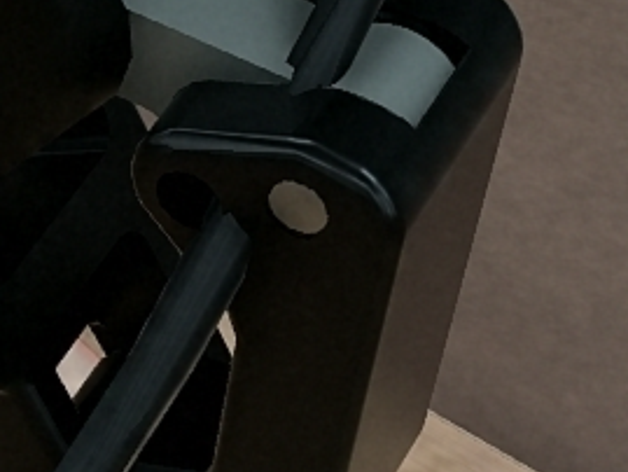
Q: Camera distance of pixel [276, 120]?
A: Looks like 24.6 cm.
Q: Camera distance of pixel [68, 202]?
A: Looks like 28.3 cm.
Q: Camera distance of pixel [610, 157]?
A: Looks like 45.0 cm.
